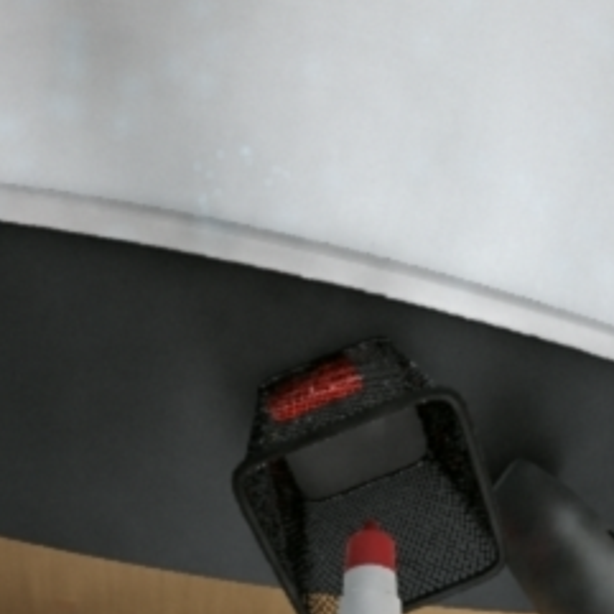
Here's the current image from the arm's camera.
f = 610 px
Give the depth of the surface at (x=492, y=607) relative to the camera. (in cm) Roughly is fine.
Roughly 33 cm from the viewpoint.

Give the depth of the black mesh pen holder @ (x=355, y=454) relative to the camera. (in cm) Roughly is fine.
I'd say 30 cm.

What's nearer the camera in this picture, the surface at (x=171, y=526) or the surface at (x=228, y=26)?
I'd say the surface at (x=228, y=26).

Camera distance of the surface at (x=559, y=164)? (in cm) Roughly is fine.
Roughly 28 cm.

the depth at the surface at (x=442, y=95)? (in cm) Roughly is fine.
The depth is 27 cm.

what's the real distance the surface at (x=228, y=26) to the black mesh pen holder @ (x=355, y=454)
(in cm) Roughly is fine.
About 22 cm apart.

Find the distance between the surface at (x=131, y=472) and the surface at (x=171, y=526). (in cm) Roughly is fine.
4 cm

